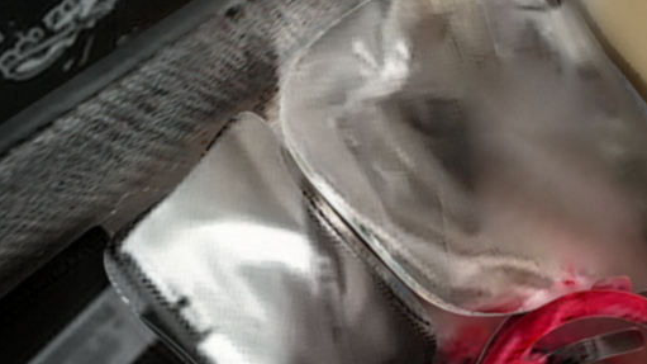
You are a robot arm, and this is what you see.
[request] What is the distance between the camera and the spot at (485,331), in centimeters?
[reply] 24.6
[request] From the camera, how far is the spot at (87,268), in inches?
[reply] 8.3
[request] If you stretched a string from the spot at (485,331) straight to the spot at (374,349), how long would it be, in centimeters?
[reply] 4.5
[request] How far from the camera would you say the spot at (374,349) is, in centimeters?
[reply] 21.4
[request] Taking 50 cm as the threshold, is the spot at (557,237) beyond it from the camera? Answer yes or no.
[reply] No.
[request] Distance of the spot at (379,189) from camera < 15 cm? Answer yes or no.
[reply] No.
